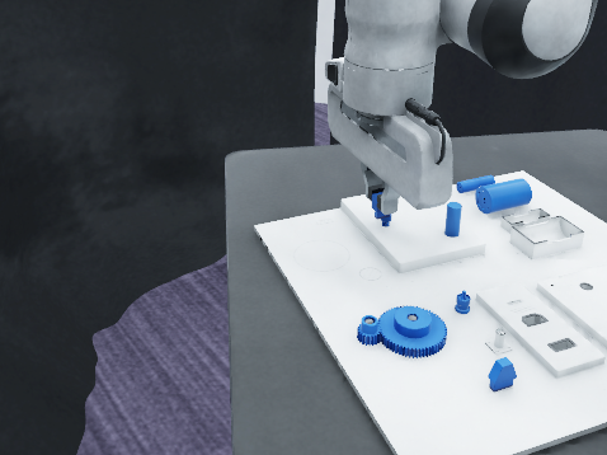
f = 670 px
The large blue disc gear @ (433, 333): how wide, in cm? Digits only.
5.9
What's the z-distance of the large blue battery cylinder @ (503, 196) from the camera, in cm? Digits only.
79.8
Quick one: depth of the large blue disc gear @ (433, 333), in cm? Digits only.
60.4
